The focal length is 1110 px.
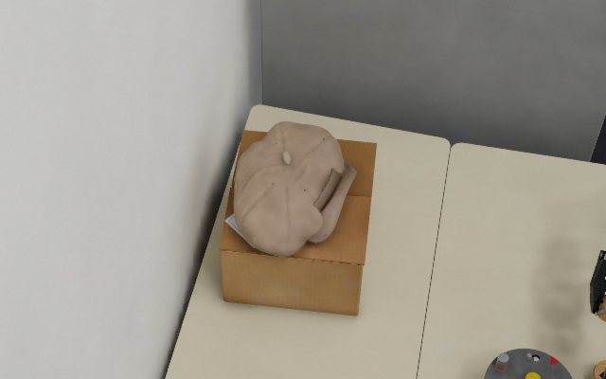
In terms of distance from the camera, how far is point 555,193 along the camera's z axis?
6.531 feet

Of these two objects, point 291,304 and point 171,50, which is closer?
point 171,50

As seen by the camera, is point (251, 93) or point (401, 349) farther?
point (251, 93)

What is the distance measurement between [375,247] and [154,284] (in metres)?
0.440

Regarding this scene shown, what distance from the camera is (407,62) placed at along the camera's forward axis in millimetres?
2035

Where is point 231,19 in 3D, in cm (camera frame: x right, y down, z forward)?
(-12.5, -29.6, 192.8)

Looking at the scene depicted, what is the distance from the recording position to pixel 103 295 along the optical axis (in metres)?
1.364

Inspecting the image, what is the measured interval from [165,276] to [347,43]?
0.593 meters

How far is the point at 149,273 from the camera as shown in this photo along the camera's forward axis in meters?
1.592

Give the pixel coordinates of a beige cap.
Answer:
[280, 206]

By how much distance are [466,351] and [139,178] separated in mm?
644

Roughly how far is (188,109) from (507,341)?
0.636 metres

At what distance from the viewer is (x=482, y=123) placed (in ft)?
6.965

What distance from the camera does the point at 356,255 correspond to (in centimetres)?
170.9

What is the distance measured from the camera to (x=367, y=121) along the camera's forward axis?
218.1cm

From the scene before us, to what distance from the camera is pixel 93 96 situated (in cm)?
119.9

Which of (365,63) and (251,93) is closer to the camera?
(365,63)

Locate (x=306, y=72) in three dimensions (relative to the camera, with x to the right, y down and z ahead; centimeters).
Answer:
(0.6, -22.3, 210.6)
